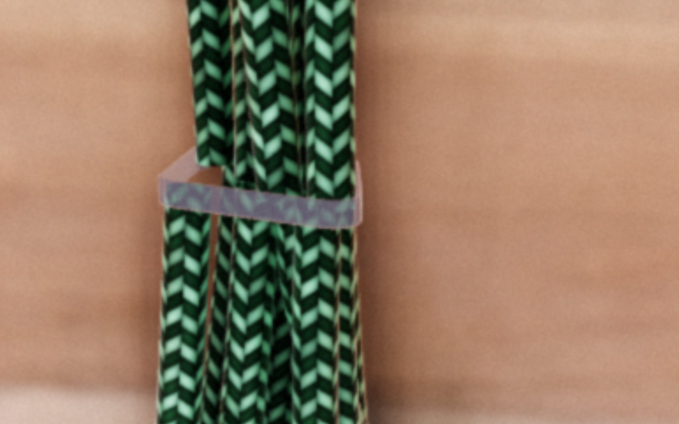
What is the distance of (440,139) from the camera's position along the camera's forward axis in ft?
0.40

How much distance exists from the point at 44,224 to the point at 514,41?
0.150 feet

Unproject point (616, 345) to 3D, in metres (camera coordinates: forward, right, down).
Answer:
(0.126, 0.026, 0.013)

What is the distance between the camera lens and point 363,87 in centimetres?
12.0

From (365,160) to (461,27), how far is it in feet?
0.05

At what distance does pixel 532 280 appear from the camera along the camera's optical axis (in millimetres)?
124

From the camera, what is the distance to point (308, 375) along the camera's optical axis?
110mm

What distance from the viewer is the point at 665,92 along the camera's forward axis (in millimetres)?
119

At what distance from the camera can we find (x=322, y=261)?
10.8 centimetres

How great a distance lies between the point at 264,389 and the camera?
11.6 cm

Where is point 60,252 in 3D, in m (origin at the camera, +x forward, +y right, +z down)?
(0.125, -0.026, 0.004)

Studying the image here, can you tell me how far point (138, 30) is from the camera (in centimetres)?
11.9

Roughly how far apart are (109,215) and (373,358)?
2.8 cm

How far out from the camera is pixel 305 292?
109 mm

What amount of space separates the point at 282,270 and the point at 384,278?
0.01 metres

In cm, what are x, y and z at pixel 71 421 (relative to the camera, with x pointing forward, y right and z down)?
(12.9, -2.6, 2.0)

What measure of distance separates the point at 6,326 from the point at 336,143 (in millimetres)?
42

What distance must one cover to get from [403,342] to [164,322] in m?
0.03
